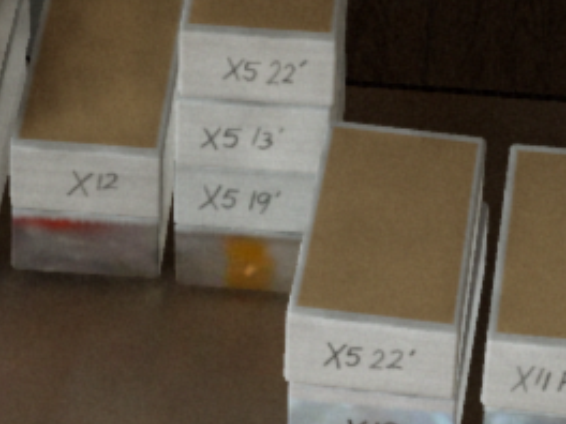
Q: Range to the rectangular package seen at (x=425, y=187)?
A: 1.66 meters
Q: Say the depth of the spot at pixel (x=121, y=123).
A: 1.76 meters
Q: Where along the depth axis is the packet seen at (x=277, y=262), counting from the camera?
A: 1.77 meters
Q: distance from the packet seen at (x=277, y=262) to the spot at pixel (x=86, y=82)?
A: 0.16 meters
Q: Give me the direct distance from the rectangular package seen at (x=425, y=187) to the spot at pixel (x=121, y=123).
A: 0.21 meters
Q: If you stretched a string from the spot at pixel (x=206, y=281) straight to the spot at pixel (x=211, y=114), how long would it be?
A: 0.12 meters
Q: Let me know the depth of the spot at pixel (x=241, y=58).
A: 1.69 meters
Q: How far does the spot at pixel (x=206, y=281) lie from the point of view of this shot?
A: 1.79 meters
